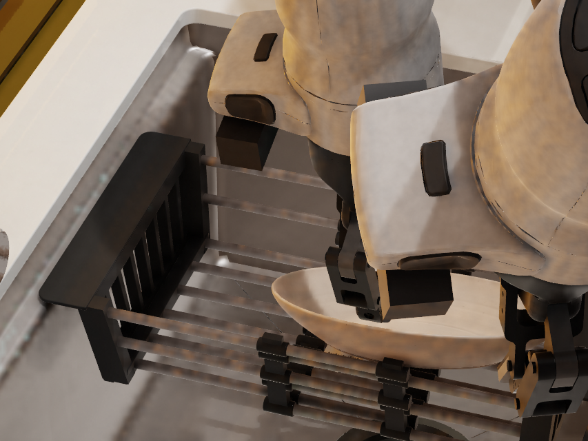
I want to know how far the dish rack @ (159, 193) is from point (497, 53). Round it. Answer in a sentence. It comes to 0.3 metres.
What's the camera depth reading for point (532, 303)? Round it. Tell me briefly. Close to 1.1 metres.
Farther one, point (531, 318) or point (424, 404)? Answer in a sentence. It would be point (424, 404).
